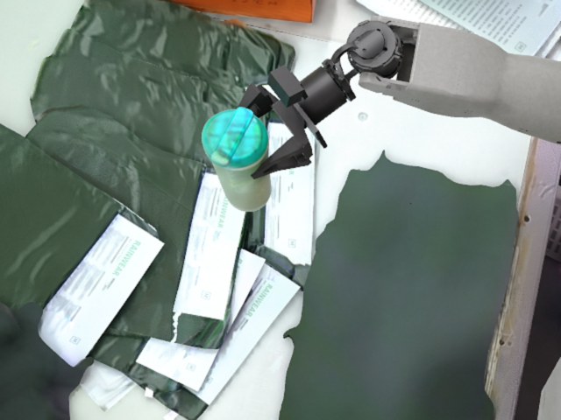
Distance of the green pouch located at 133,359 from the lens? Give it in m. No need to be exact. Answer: 2.2 m
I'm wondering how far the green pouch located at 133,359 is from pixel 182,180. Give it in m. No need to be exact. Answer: 0.3 m
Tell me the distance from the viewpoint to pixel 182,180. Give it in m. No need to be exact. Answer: 2.2 m
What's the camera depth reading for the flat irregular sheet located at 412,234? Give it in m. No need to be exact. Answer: 2.2 m
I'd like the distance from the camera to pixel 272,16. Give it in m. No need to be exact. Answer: 2.4 m
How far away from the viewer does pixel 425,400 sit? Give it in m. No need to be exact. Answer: 2.1 m
